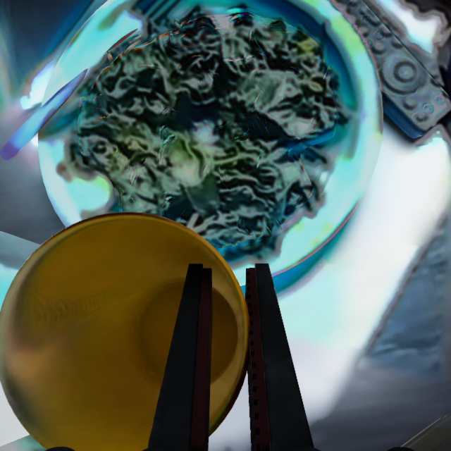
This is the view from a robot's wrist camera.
Projected onto the approach axis, the distance from the fingertips to the utensil comes to 21.4 cm.
Laterally, the utensil lies away from the gripper tips by 13.4 cm left.
